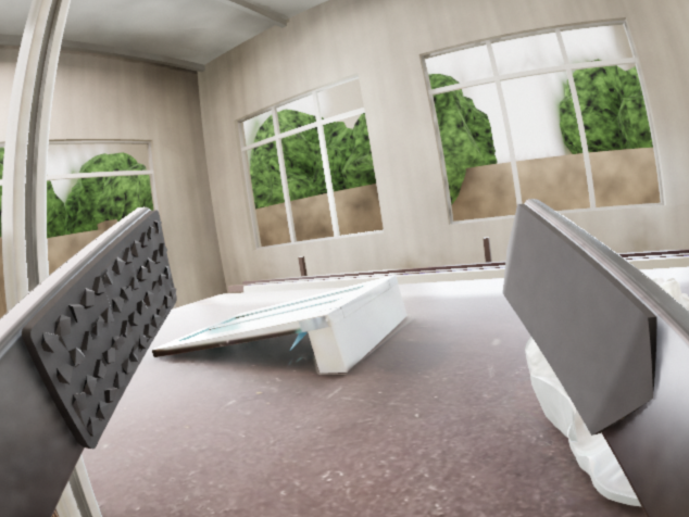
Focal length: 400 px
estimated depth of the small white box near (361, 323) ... 667 mm.
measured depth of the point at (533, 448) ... 312 mm.
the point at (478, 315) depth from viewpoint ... 791 mm.
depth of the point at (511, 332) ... 646 mm.
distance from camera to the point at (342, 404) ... 484 mm.
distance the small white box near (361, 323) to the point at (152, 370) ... 441 mm.
